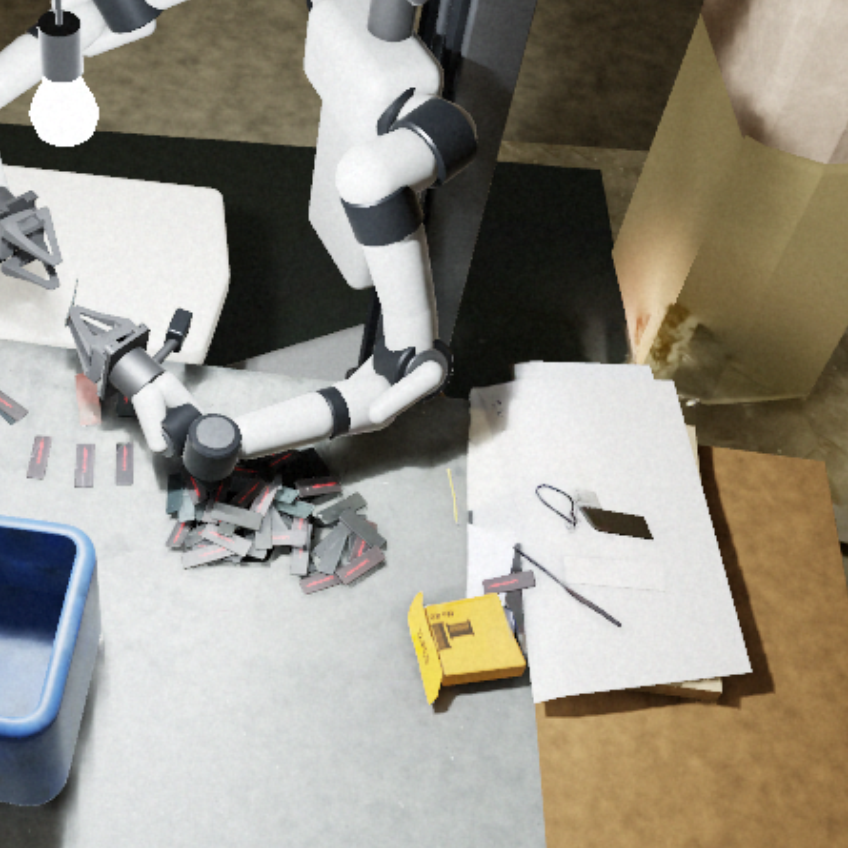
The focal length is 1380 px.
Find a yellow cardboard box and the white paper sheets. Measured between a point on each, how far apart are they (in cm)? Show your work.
Yellow cardboard box: at (479, 625), depth ≈ 164.0 cm
White paper sheets: at (578, 431), depth ≈ 185.2 cm
Offset in the image plane ≈ 25.7 cm
Depth offset = 185.2 - 164.0 = 21.2 cm
Total distance = √(offset in the image plane² + depth offset²) = √(25.7² + 21.2²) = 33.3 cm
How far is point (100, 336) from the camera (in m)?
1.671
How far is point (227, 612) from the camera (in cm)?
164.5
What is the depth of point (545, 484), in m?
1.784
